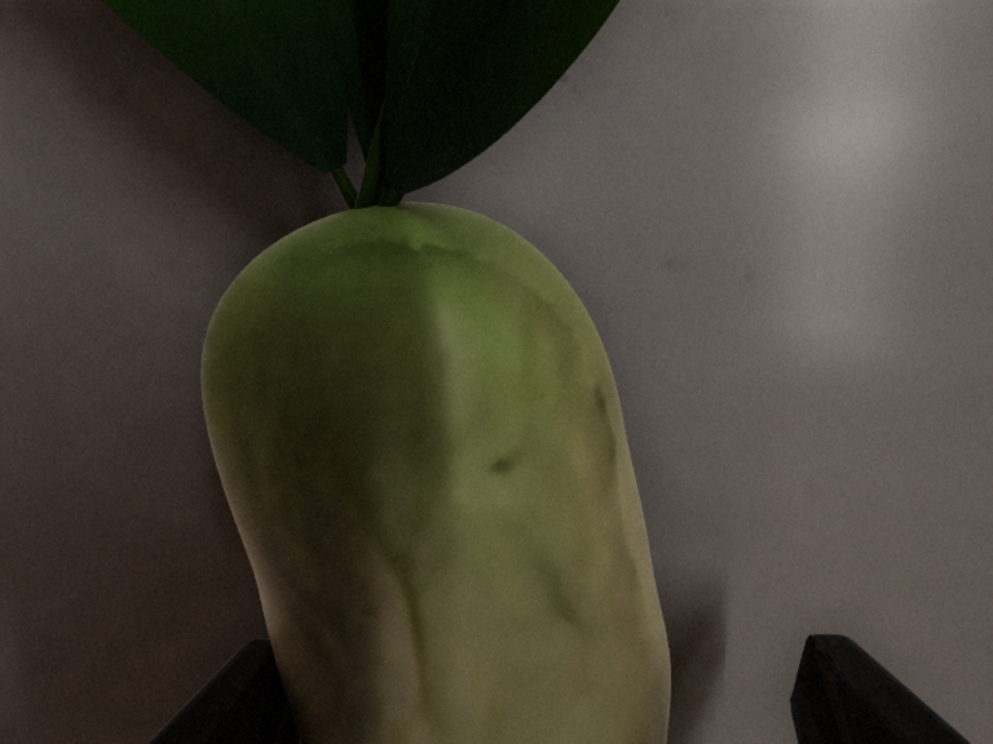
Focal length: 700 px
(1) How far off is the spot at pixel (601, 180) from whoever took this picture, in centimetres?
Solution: 9.8 centimeters from the camera.
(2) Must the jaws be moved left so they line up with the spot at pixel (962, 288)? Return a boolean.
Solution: false
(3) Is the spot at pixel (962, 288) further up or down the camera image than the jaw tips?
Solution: In the camera image, the spot at pixel (962, 288) appears further up.
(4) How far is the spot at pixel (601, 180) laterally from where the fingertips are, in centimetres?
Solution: 0.7 centimeters right, more or less.
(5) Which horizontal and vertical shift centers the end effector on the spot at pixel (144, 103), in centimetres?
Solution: Go 5.7 centimeters left and 7.0 centimeters up.
